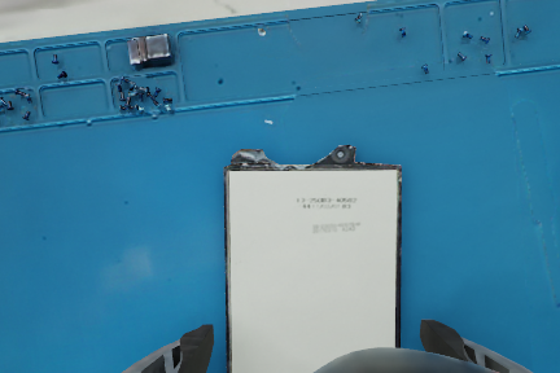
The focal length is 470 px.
Question: What advance is still needed to bring the fingertips level with the point at <88, 172>, in cm? A rough figure will do. Tell me briefly.
Answer: Something like 3cm.

Question: how far from the point at <228, 140> are the gripper tips right now
[cm] A rough figure will do. Tell me briefly.
Answer: 9cm from the fingertips.

Question: How far is the point at <88, 172> laterally from where the fingertips are, in cm? A rough figure will do. Tell me briefly.
Answer: Maybe 9cm left.

Question: Vertically, in the gripper's view, how far is the point at <88, 172> from the jaws' center line, in cm? A rough figure will do. Answer in a sentence.
Answer: You need 6cm up.

